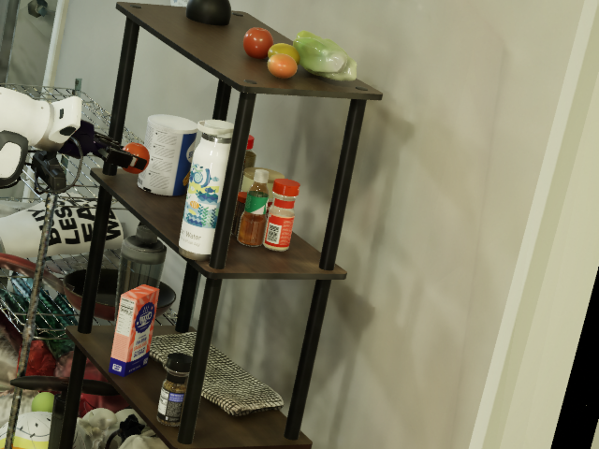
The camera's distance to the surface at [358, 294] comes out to 3.86 meters.
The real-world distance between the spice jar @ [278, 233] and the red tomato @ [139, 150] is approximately 0.32 meters.
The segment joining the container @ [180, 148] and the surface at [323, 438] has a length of 0.65 meters.
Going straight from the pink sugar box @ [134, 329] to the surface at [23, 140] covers 0.47 meters.
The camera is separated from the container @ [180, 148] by 3.91 meters.
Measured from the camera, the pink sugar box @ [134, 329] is 3.90 meters away.
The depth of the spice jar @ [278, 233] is 3.72 meters.
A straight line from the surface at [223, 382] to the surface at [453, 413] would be 0.59 meters long.
